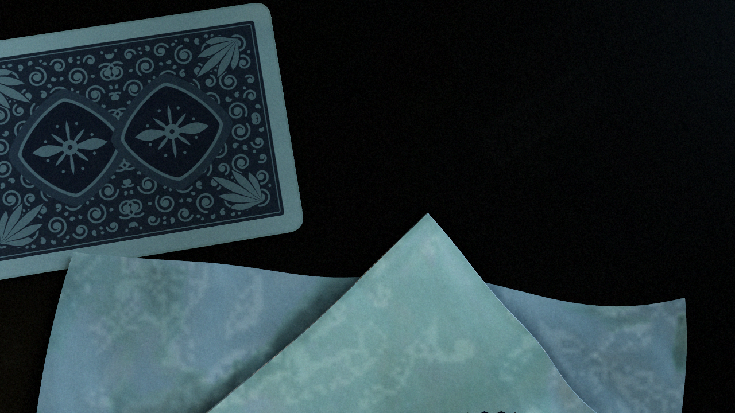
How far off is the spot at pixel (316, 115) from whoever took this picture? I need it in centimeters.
21.7 centimeters
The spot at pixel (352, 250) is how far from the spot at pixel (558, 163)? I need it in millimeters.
61 millimeters
